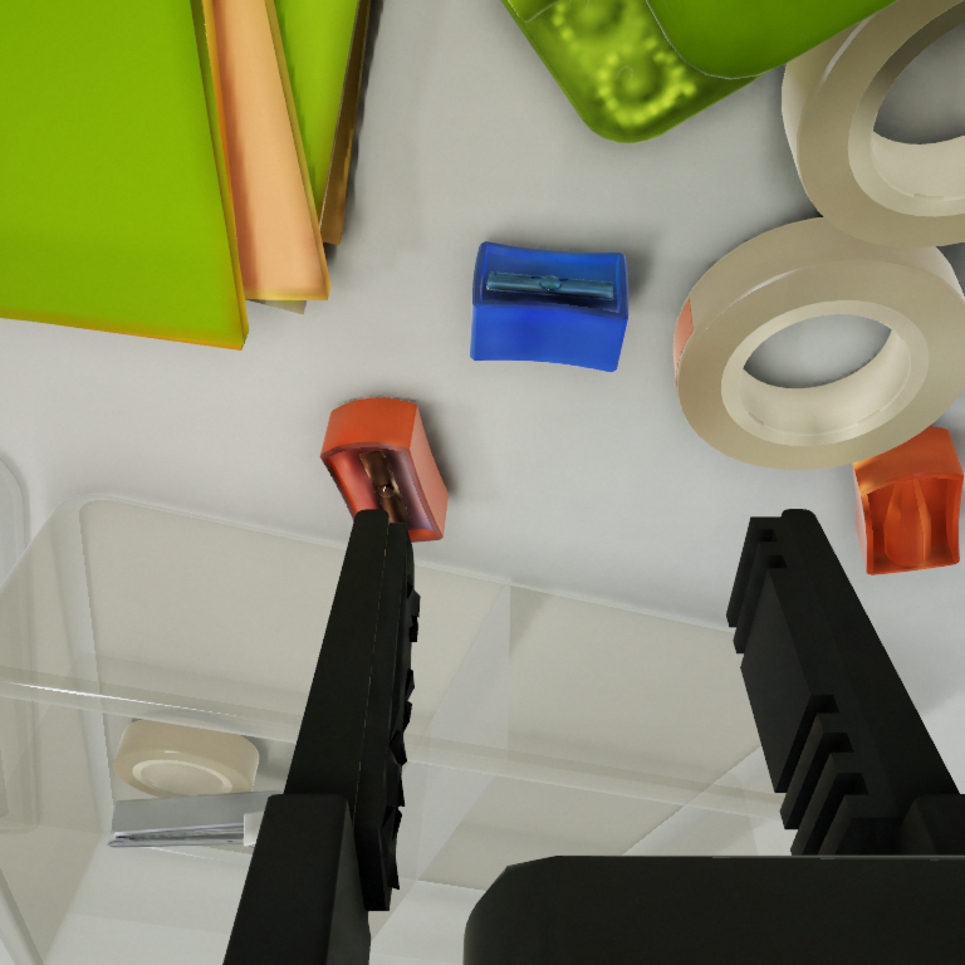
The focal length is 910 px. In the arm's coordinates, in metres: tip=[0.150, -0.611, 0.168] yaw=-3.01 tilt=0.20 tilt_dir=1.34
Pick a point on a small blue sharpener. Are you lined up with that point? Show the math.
Small blue sharpener: at (550, 310)
Spot straight below the gripper: (581, 209)
Offset right in the picture ≈ -0.005 m
Offset up in the picture ≈ -0.007 m
Picture right, in the arm's axes = (cos(yaw), sin(yaw)) = (cos(-3.01), sin(-3.01)) = (-0.991, -0.131)
Picture up, in the arm's axes = (-sin(yaw), cos(yaw)) = (0.131, -0.991)
Move = offset right × picture right + offset up × picture up = -0.005 × (-0.991, -0.131) + (-0.007) × (0.131, -0.991) = (0.004, 0.008) m
New position = tip + move = (0.150, -0.611) + (0.004, 0.008) = (0.154, -0.603) m
Distance to move = √(0.004² + 0.008²) = 0.009 m
Lined up (within 0.02 m)? 0.009 < 0.02, so yes
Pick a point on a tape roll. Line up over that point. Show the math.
Tape roll: at (705, 353)
Spot straight below the gripper: (581, 209)
Offset right in the picture ≈ 0.023 m
Offset up in the picture ≈ -0.018 m
Picture right, in the arm's axes = (cos(yaw), sin(yaw)) = (cos(-3.01), sin(-3.01)) = (-0.991, -0.131)
Picture up, in the arm's axes = (-sin(yaw), cos(yaw)) = (0.131, -0.991)
Move = offset right × picture right + offset up × picture up = 0.023 × (-0.991, -0.131) + (-0.018) × (0.131, -0.991) = (-0.025, 0.015) m
New position = tip + move = (0.150, -0.611) + (-0.025, 0.015) = (0.125, -0.596) m
Distance to move = √((-0.025)² + 0.015²) = 0.029 m
Lined up already (within 0.02 m)? 0.029 ≥ 0.02, so no
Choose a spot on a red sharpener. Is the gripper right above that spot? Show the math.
Red sharpener: at (390, 468)
Spot straight below the gripper: (581, 209)
Offset right in the picture ≈ -0.036 m
Offset up in the picture ≈ -0.056 m
Picture right, in the arm's axes = (cos(yaw), sin(yaw)) = (cos(-3.01), sin(-3.01)) = (-0.991, -0.131)
Picture up, in the arm's axes = (-sin(yaw), cos(yaw)) = (0.131, -0.991)
Move = offset right × picture right + offset up × picture up = -0.036 × (-0.991, -0.131) + (-0.056) × (0.131, -0.991) = (0.028, 0.060) m
New position = tip + move = (0.150, -0.611) + (0.028, 0.060) = (0.178, -0.551) m
Distance to move = √(0.028² + 0.060²) = 0.066 m
Lined up (within 0.02 m)? 0.066 ≥ 0.02, so no
